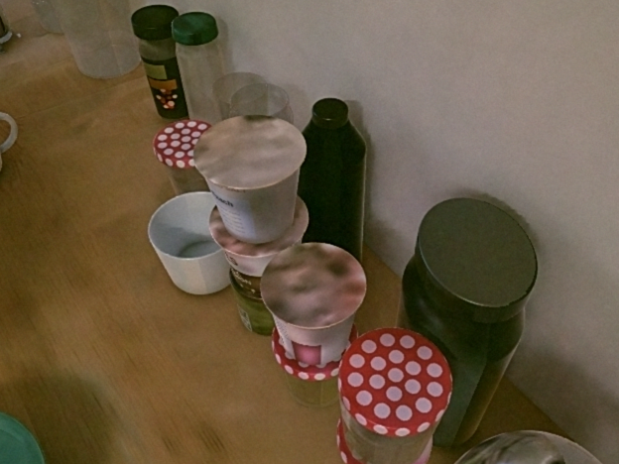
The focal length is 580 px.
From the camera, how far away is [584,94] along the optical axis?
14.31 inches

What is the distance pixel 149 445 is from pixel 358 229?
0.976 ft

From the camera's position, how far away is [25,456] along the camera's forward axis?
50.5 cm

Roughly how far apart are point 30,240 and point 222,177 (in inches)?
15.73

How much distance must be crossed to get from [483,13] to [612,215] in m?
0.166

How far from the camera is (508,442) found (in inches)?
13.78

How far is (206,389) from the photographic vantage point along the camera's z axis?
0.591m

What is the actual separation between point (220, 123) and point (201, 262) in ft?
0.569

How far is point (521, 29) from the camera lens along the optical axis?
38.0 cm

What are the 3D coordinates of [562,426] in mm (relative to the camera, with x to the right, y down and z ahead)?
(243, 187, 548)

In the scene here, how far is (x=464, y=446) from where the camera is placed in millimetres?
544

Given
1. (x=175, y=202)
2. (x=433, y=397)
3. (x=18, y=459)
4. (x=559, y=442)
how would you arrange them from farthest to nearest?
1. (x=175, y=202)
2. (x=18, y=459)
3. (x=433, y=397)
4. (x=559, y=442)

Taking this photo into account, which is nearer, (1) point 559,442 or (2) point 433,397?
(1) point 559,442

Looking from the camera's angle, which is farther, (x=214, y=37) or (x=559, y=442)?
(x=214, y=37)

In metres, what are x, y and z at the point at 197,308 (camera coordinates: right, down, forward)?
(-0.125, 0.087, 0.657)

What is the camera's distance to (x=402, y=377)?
391mm

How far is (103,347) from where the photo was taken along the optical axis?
627 mm
